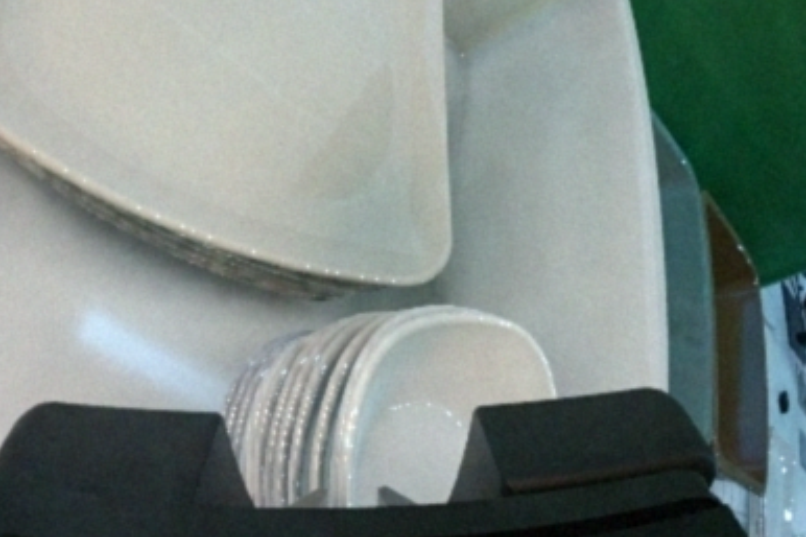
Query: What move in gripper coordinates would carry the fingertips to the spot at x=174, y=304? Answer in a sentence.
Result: The fingertips will meet the spot at x=174, y=304 after a gripper-frame move of 8 centimeters to the left, 1 centimeter down and 12 centimeters forward.
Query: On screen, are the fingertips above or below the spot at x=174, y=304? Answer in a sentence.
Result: In the shot, the fingertips are below the spot at x=174, y=304.
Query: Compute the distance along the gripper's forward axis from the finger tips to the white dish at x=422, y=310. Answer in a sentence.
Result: The gripper's remaining advance to be level with the white dish at x=422, y=310 is 7 centimeters.
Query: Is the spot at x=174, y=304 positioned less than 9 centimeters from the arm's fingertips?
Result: no
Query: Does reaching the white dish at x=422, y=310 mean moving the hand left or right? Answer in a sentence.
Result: The white dish at x=422, y=310 lies to the gripper's right.
